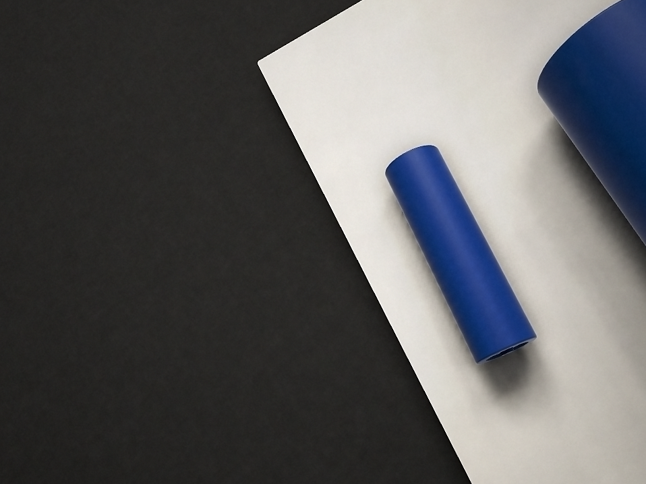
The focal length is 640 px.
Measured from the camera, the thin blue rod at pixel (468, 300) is 0.135m away.
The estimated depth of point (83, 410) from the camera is 0.174m.
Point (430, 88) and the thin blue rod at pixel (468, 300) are 0.060m apart.
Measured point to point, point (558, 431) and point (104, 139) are 0.150m apart.
